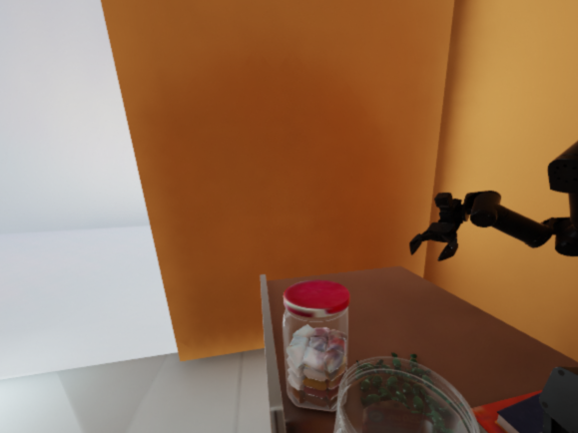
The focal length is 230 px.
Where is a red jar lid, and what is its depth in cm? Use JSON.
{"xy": [310, 299], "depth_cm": 37.0}
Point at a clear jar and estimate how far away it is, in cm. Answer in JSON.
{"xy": [302, 344], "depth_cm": 36.4}
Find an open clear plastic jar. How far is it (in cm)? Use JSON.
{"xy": [363, 412], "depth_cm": 27.9}
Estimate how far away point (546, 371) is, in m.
0.465
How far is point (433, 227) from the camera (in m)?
0.850
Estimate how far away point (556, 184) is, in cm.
61.1
